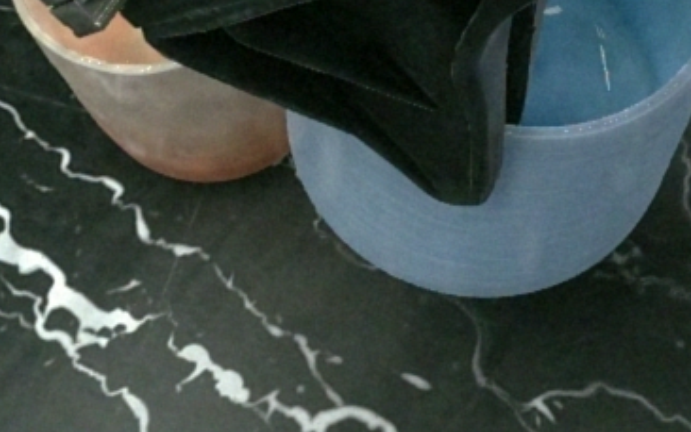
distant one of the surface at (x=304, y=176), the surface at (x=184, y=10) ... the surface at (x=304, y=176)
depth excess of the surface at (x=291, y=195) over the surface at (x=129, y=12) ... 22.2 cm
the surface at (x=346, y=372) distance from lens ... 41.3 cm
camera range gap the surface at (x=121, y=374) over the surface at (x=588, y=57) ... 7.5 cm
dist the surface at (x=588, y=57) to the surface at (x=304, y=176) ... 8.8 cm
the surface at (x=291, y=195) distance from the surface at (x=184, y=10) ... 23.2 cm
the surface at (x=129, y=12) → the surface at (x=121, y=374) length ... 22.6 cm
